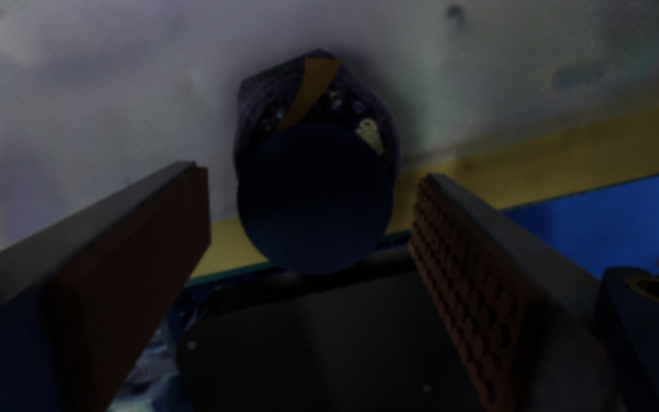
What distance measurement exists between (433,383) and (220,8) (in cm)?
59.1

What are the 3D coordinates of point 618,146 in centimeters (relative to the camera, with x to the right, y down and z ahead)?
(9.0, -1.8, 12.0)

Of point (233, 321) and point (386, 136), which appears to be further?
point (233, 321)

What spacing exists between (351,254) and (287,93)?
1.92 inches

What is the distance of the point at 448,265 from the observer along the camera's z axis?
70mm

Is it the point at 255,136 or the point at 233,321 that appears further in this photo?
the point at 233,321

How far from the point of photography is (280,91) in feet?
0.345

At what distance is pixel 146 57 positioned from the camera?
11.1 cm

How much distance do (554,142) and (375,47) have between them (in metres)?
0.062

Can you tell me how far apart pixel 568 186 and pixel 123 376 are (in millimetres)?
128

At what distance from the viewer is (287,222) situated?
0.109 meters

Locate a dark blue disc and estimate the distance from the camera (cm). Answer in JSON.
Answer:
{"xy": [331, 183], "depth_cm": 10.6}

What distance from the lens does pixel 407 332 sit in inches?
21.70

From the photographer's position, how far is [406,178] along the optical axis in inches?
4.77

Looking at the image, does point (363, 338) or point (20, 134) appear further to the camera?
point (363, 338)

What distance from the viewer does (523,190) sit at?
12.3 centimetres

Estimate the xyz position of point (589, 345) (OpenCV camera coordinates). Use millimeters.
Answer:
(25, 14, 38)

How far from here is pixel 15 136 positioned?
0.115 metres
